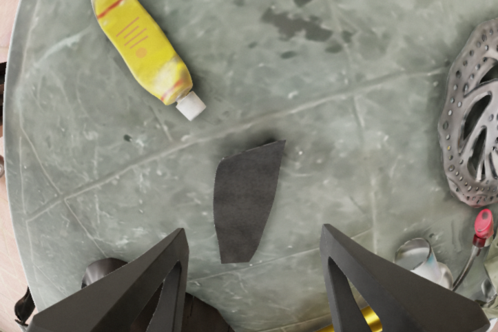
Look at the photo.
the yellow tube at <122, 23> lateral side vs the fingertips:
left
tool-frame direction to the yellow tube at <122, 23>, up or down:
up
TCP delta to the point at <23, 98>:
6.4in left, then 2.6in up, then 2.3in forward
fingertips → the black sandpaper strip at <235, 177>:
2.4in
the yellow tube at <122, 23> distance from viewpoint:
4.4in
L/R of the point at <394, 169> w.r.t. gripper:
right
